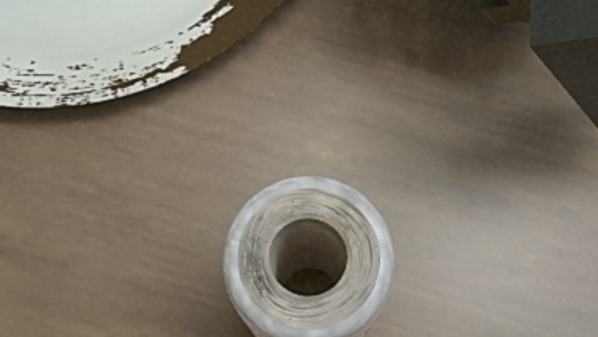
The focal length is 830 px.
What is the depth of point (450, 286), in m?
0.33
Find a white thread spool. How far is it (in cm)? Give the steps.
Pixel: (322, 206)
Edge pixels: (247, 204), (370, 327)
Span in pixels = sqrt((370 - 247)^2 + (327 - 204)^2) = 174 px
True span ≈ 4.9 cm
Depth = focal length * true span / span in pixels = 830 * 4.9 / 174 = 23.4 cm
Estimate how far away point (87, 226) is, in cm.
34.0
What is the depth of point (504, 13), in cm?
32.1
